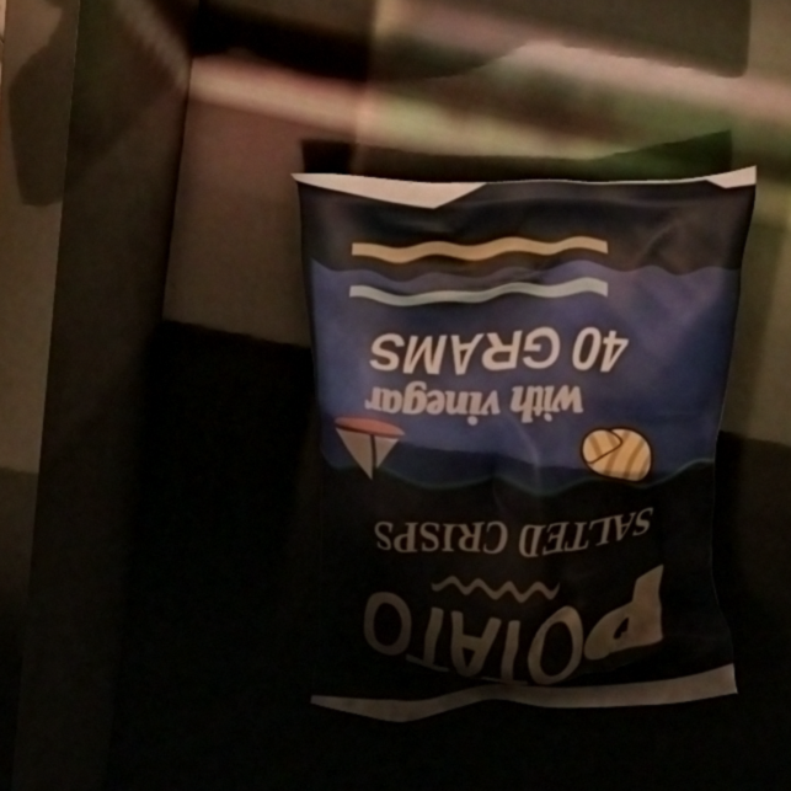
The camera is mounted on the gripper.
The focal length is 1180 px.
The chip bag is approximately 126 millimetres in width.
The object referred to as the chip bag is roughly 176 millimetres long.
The chip bag lies at roughly 358 millimetres from the camera.
